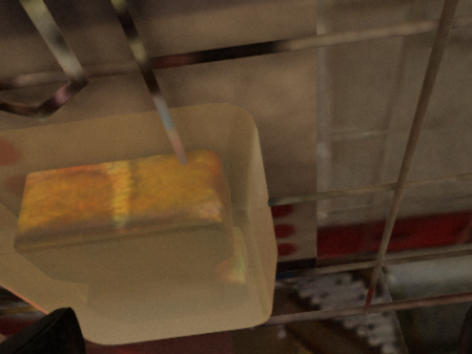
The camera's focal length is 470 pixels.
1. What lateral correction lines the TCP up with the point at (297, 46)? Reply in plain English.
It's 0.5 centimetres right.
2. How far do I need to slide sideways to line up with the point at (313, 312)? Reply in plain English.
Estimate: 1.8 centimetres right.
3. Along the approach vector, what's the offset from the TCP to the point at (297, 46)? Reply in plain English.
0.9 centimetres or so.
4. From the wrist camera, does the point at (442, 321) show up left or right of the gripper? Reply in plain English.
Easy: right.
